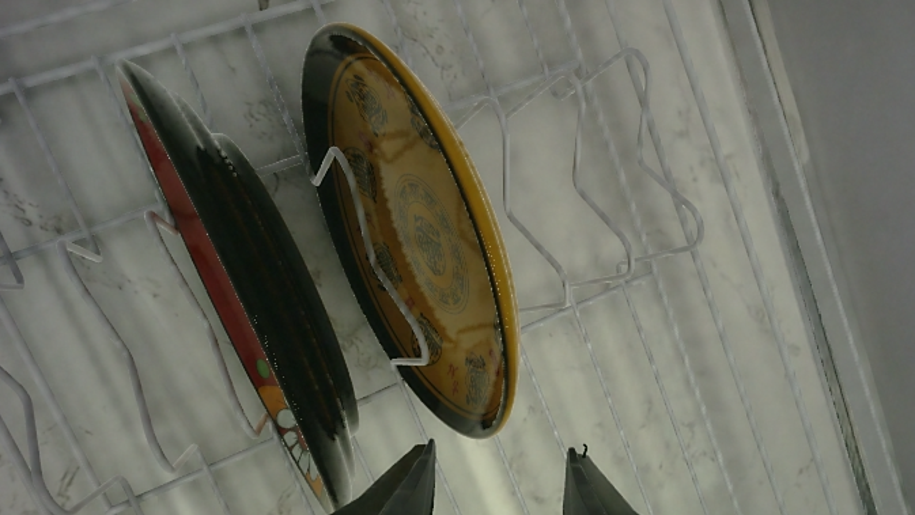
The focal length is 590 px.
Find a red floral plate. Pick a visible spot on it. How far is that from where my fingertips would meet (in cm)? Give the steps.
Where the fingertips would meet: at (496, 441), depth ≈ 13.9 cm
Red floral plate: at (294, 387), depth ≈ 13.8 cm
Forward = object depth - fingertip depth = 13.8 - 13.9 = -0.1 cm
Right of the fingertips ≈ -4.7 cm
Down from the fingertips ≈ -1.3 cm
Total distance = sqrt(forward^2 + right^2 + down^2) = sqrt((-0.1)^2 + (-4.7)^2 + (-1.3)^2) = 4.9 cm
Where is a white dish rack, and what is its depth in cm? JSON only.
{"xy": [6, 440], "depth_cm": 21.1}
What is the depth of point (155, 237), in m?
0.185
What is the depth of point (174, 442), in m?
0.277
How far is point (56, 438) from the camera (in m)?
0.266
